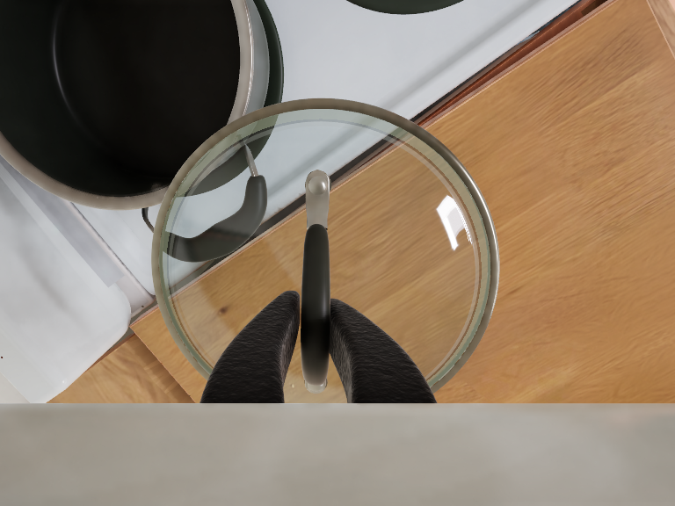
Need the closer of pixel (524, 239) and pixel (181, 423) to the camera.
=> Pixel (181, 423).
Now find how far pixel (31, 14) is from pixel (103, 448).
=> Looks like 33.5 cm.
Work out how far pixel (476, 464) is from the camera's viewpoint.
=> Close to 8.0 cm.
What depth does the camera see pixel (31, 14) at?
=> 29.3 cm or so.
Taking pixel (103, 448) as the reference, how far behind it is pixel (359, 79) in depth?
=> About 26.9 cm.
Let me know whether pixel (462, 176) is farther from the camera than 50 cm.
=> no
